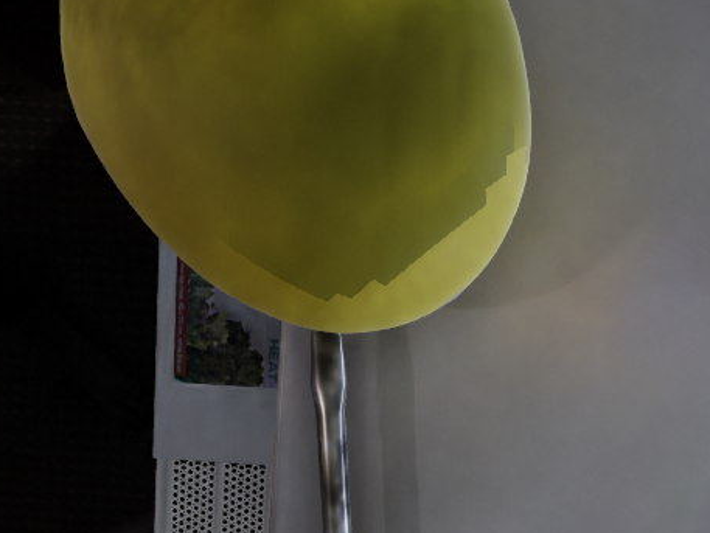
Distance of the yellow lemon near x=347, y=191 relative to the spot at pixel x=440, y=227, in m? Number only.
0.013
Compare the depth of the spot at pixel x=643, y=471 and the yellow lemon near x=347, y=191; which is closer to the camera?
yellow lemon near x=347, y=191
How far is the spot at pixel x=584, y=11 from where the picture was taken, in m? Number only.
0.119
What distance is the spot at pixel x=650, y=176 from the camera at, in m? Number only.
0.113
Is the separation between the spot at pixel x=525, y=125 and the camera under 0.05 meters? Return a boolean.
false
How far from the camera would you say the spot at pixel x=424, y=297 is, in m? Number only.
0.070
